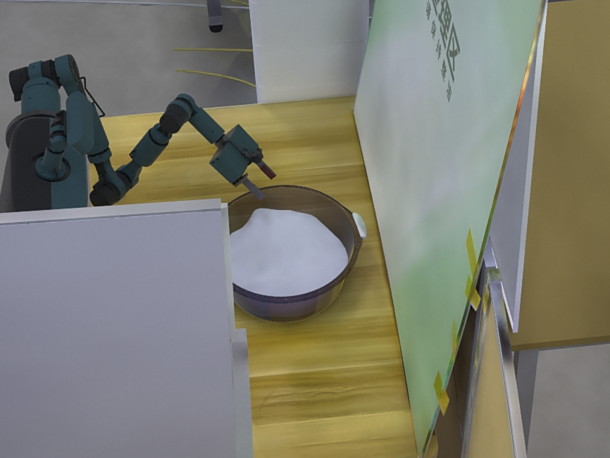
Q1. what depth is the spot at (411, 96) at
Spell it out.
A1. Four hundred twenty-nine centimetres.

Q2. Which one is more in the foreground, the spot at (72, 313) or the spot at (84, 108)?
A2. The spot at (72, 313).

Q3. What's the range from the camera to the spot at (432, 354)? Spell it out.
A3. Four hundred ten centimetres.

